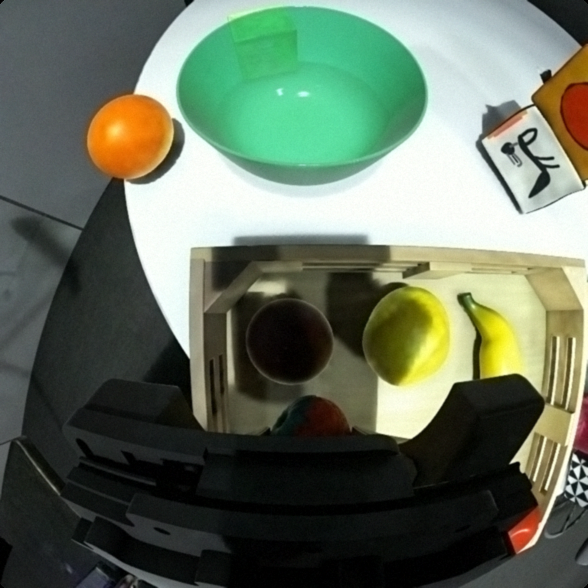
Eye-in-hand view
Which of the green bowl at [332, 115] or the yellow toy fruit at [420, 327] is the shorter distance from the camera?
Answer: the yellow toy fruit
Give me the depth of the orange ball at [136, 121]. Answer in centimetres.
Answer: 15cm
What's the distance to point [560, 458] from the camera position? Answer in centimetres.
Answer: 14cm
How much extra distance from the camera does the yellow banana at [502, 340] have compared with point [352, 540]? Answer in centimetres.
Answer: 14cm
How far is the green bowl at [332, 115] from the orange ball at [136, 121]? Answer in centimetres.
Answer: 16cm
